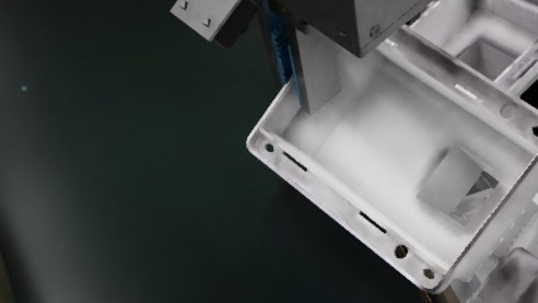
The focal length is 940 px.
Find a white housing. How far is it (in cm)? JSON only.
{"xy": [417, 131], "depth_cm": 49.3}
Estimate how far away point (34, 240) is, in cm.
58.0
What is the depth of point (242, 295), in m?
0.547
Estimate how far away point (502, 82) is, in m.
0.578
